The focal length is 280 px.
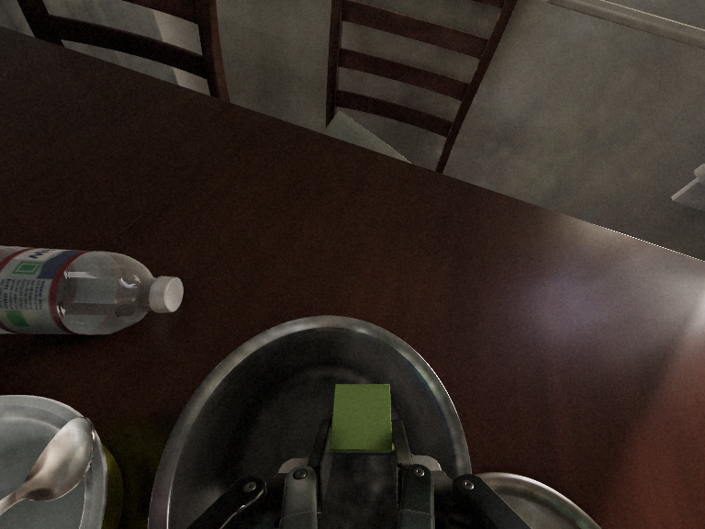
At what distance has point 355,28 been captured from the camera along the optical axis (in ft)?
2.618

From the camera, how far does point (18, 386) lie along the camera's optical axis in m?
0.220

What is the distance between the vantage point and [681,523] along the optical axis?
20.4cm

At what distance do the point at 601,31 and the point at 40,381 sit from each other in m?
1.082

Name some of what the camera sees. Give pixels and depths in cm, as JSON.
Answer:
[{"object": "chair", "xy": [401, 22], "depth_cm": 68.8}, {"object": "plastic water bottle", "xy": [39, 287], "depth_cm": 20.2}]

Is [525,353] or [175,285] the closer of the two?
[175,285]

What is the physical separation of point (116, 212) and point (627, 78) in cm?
105.8

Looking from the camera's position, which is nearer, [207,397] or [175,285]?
[207,397]

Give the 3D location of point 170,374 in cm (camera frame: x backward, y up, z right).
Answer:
(-23.3, -8.7, -14.2)

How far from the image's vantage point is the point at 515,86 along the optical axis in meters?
0.747

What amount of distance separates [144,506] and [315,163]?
378 mm

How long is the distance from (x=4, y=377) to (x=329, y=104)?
2.760 ft

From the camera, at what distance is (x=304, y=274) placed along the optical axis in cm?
29.9

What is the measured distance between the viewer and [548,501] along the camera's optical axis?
202mm

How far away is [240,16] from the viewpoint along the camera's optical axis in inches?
35.31

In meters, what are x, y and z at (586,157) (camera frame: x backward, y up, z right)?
(-0.802, 0.320, 0.706)

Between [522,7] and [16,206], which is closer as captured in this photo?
[16,206]

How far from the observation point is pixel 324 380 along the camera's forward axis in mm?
237
